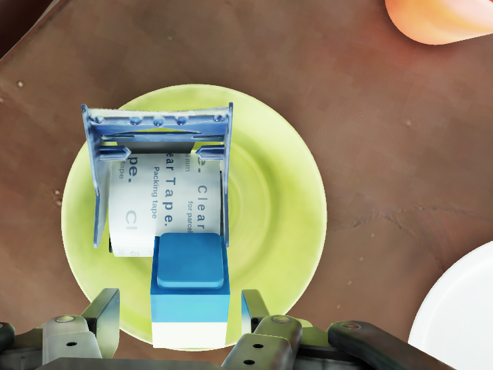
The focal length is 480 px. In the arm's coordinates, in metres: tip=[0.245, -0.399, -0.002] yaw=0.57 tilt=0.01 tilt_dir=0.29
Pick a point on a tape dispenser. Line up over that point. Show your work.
Tape dispenser: at (166, 185)
Where the gripper would land: (182, 306)
Error right in the picture ≈ -0.007 m
Error up in the picture ≈ 0.048 m
Picture right, in the arm's axes = (cos(yaw), sin(yaw)) = (cos(0.57), sin(0.57)) = (0.842, 0.540)
Picture up, in the arm's axes = (-sin(yaw), cos(yaw)) = (-0.540, 0.842)
Move = error right * picture right + error up * picture up = -0.007 * (0.842, 0.540) + 0.048 * (-0.540, 0.842) = (-0.032, 0.037) m
New position = tip + move = (0.245, -0.399) + (-0.032, 0.037) = (0.213, -0.362) m
Distance to move = sqrt((-0.032)^2 + 0.037^2) = 0.049 m
Lined up before the move (within 0.02 m)? 0.049 >= 0.02, so no
